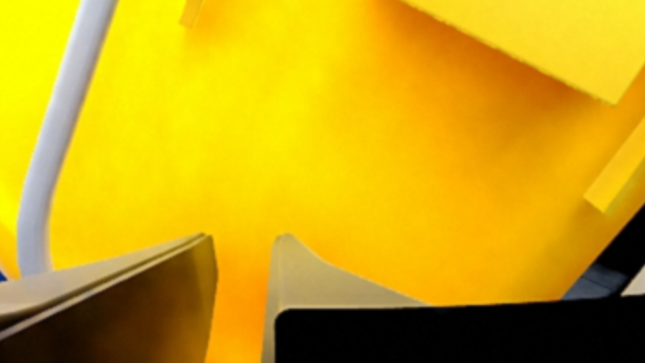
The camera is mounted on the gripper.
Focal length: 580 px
> Can you tell me which is farther away, pixel (538, 12) or pixel (106, 167)? Reply in plain English.
The more distant is pixel (106, 167).
> Along the viewing direction, how far away is pixel (248, 31) (inches)? Roughly is fine. Reply in plain English.
4 inches from the camera.
> what is distance of pixel (461, 132) to the camera
(Unit: inches) Roughly is fine. Reply in plain English.
4 inches from the camera.
> Tell me if pixel (151, 50) is beyond 2 inches from the camera. Reply YES or NO.
YES
> For this image, is pixel (326, 224) less than 9.6 inches away from the camera? Reply YES or NO.
YES
